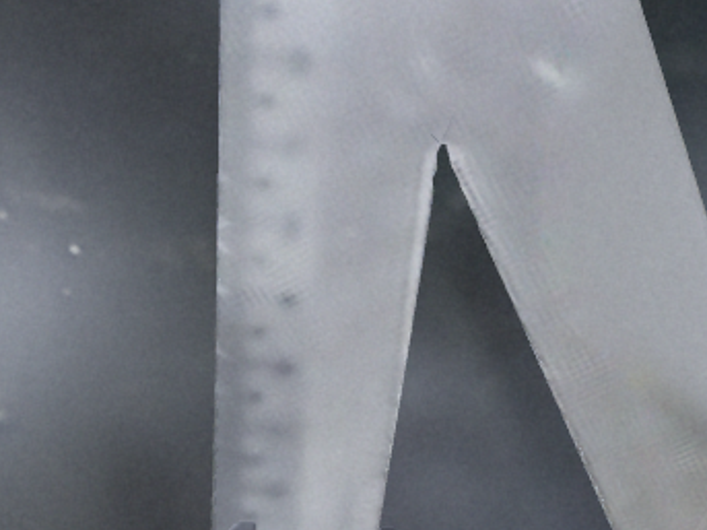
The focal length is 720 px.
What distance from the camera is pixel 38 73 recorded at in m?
0.144

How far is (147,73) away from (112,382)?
72 millimetres

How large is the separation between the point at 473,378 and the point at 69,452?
100 mm

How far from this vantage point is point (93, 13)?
141 millimetres

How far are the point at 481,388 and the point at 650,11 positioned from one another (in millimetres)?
89

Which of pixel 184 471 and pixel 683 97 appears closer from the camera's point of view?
pixel 683 97

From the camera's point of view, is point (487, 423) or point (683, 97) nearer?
point (683, 97)

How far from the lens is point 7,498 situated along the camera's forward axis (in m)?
0.180

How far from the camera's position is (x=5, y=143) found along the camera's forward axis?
14.9cm

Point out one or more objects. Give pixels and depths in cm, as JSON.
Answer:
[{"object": "translucent grey set square", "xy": [569, 203], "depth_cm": 9.0}]

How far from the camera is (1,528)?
0.184m

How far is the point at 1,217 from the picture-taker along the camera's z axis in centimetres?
15.5

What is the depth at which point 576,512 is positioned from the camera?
7.25 inches

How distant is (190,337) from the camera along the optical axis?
6.51 inches

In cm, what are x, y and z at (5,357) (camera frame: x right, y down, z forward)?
(-8.1, 2.2, 16.7)

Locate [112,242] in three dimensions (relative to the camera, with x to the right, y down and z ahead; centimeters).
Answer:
(-5.3, -0.5, 15.7)

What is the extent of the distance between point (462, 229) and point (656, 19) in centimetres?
5.6
